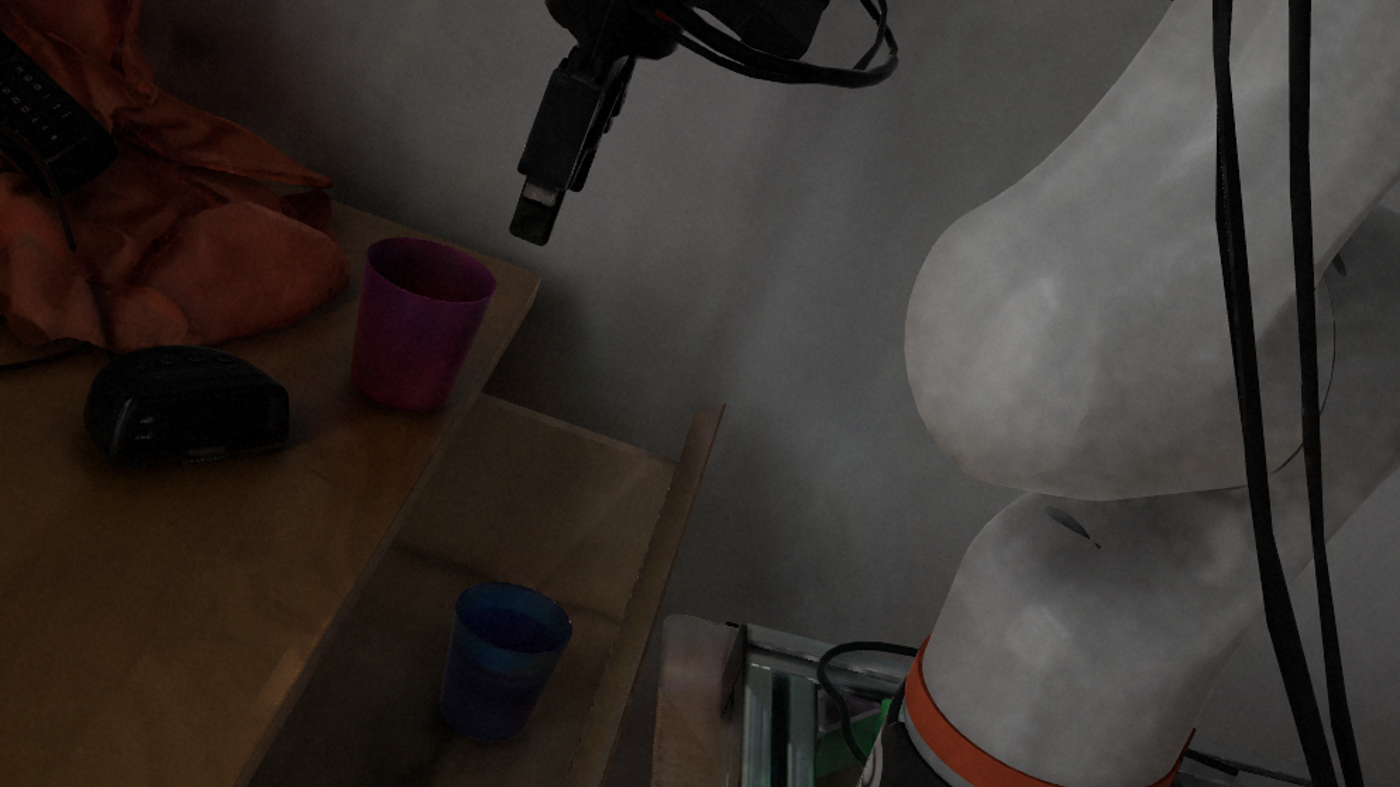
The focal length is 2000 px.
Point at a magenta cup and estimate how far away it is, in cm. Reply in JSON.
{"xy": [409, 302], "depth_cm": 112.7}
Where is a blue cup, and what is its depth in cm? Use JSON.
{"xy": [512, 679], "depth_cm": 126.8}
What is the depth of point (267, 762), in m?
1.213
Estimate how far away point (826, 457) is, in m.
1.495
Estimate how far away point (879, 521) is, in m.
1.517
